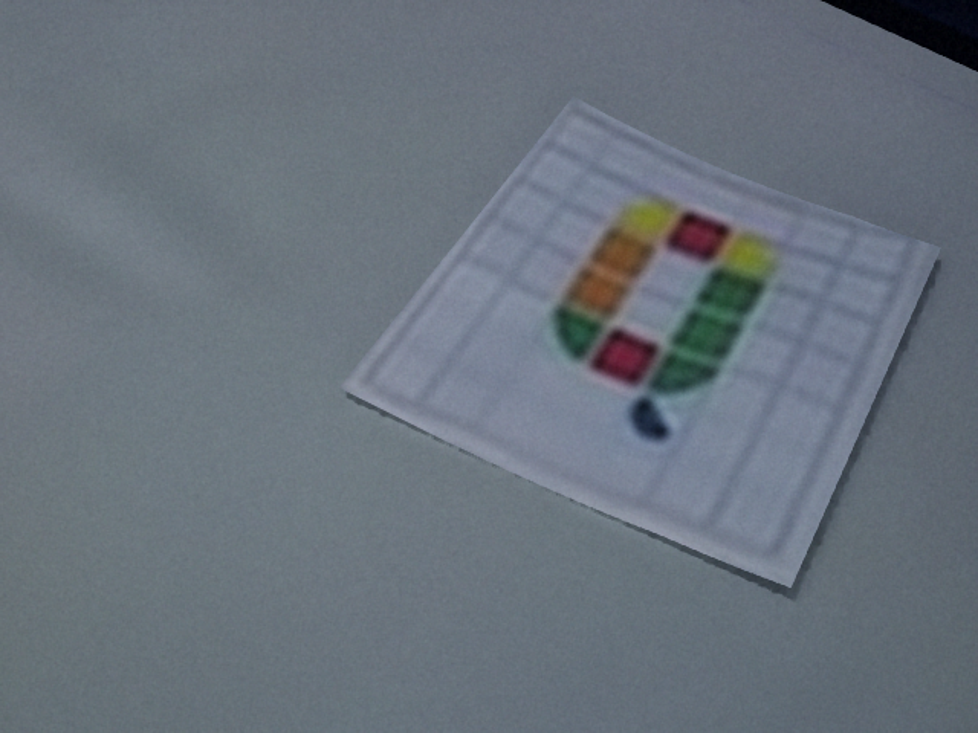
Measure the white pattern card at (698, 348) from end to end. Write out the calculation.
Real size ≈ 8.0 cm
Opposite edges: (456, 241), (864, 421)
Size in pixels = √((864 - 456)² + (421 - 241)²) = 446 px
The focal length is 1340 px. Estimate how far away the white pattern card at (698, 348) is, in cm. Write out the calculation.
Depth = focal length · real size / size in pixels = 1340 · 8.0 / 446 = 24.0 cm
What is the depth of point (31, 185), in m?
0.271
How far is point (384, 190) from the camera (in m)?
0.264
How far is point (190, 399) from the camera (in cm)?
23.4
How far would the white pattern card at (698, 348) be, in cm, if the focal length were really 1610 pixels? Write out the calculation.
Depth = focal length · real size / size in pixels = 1610 · 8.0 / 446 = 28.9 cm
